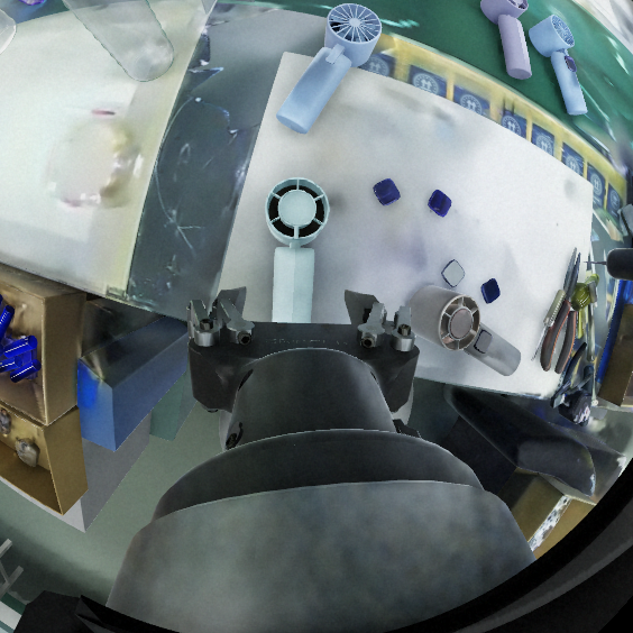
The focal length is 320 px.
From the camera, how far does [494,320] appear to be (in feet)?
1.125

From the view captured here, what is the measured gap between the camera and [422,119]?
0.972ft

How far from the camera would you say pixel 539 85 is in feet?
0.997

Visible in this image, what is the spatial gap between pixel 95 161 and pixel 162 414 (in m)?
0.652

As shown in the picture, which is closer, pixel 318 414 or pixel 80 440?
pixel 318 414

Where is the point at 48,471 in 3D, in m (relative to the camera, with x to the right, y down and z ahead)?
(-0.420, 0.267, 0.353)

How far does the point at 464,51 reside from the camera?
0.287 metres

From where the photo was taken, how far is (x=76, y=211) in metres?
0.271

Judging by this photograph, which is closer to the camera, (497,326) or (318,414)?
(318,414)

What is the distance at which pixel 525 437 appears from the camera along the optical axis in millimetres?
688

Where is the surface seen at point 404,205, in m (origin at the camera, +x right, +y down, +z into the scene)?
(0.093, -0.111, 0.310)

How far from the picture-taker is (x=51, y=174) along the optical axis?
0.258m

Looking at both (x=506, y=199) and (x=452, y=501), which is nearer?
(x=452, y=501)

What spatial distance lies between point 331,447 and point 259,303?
0.909ft

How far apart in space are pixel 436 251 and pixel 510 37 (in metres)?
0.327

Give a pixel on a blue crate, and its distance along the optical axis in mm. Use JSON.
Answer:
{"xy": [115, 384], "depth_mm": 351}

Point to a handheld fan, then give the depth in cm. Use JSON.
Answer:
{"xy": [286, 203], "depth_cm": 24.6}

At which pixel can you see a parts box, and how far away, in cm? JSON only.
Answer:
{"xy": [58, 441], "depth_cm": 29.6}

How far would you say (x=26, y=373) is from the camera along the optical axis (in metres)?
0.301

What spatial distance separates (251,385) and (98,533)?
1952 mm
